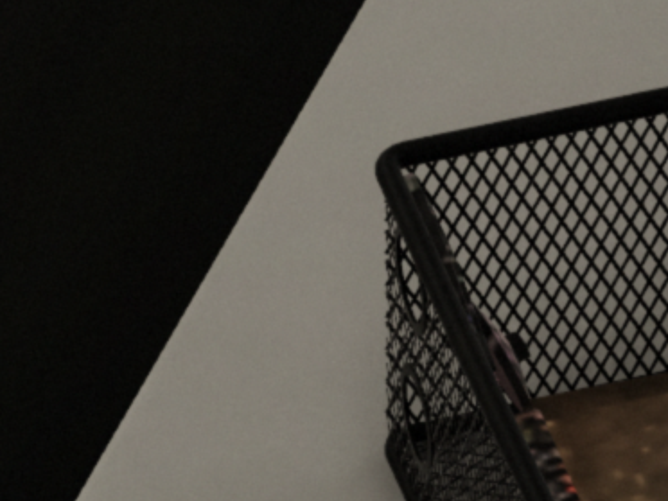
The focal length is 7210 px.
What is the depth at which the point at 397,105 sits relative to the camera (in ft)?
4.087

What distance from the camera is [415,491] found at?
3.803ft

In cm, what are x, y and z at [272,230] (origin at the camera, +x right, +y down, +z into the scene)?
(-1.0, -0.3, 122.0)

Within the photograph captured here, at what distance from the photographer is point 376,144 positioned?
4.059ft

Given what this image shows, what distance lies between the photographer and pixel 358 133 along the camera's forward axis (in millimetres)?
1240

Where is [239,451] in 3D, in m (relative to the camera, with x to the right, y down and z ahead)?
(-0.015, 0.033, 1.175)

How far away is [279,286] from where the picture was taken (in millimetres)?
1208

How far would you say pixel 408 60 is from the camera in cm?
125.6

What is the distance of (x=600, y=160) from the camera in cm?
123.1

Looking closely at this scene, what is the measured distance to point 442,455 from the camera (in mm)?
1169

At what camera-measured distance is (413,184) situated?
113.6 cm

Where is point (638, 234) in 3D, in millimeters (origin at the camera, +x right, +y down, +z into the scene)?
(49, -3, 1160)
